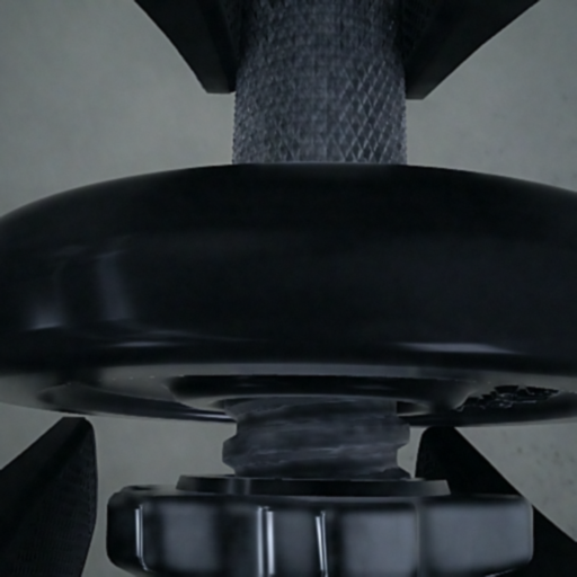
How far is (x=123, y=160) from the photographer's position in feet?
0.744

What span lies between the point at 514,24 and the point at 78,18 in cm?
14.3

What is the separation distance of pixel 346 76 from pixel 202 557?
2.41 inches

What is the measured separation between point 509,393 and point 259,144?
0.046 meters

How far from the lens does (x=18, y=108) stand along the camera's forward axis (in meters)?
0.227

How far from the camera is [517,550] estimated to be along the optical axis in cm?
7.6

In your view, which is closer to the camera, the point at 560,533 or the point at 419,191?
the point at 419,191

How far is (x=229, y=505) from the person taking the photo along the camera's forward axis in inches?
2.84

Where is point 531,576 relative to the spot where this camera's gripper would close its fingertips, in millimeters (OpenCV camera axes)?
(33, 1, -46)

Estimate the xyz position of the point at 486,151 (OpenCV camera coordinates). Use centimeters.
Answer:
(6.5, -4.5, 22.7)

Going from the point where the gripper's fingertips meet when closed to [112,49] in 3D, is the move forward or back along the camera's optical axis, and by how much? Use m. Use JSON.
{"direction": "forward", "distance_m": 0.102}

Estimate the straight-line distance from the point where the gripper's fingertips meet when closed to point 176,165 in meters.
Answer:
0.129

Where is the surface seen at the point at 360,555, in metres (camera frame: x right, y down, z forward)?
(0.007, 0.024, 0.063)

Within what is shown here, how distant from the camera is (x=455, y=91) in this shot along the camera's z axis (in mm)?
227

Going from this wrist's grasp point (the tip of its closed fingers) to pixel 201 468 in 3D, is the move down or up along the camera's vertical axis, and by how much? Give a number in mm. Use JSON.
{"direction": "down", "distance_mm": 26}

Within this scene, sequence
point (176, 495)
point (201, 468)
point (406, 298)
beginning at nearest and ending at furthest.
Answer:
point (406, 298)
point (176, 495)
point (201, 468)

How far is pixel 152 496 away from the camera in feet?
0.232

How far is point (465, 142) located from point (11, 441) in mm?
178

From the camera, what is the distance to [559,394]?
0.307ft

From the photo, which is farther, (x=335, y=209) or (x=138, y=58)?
(x=138, y=58)

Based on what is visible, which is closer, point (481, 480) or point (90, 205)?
point (90, 205)

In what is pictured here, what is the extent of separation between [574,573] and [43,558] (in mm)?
71

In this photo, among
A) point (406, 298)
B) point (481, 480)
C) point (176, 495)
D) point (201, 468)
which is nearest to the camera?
point (406, 298)

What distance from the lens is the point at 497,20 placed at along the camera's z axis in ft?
0.278

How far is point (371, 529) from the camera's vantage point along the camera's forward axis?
0.208ft

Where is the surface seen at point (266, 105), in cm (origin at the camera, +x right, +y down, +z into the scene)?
(-0.3, -2.4, 9.3)

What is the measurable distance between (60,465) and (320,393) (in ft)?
0.162
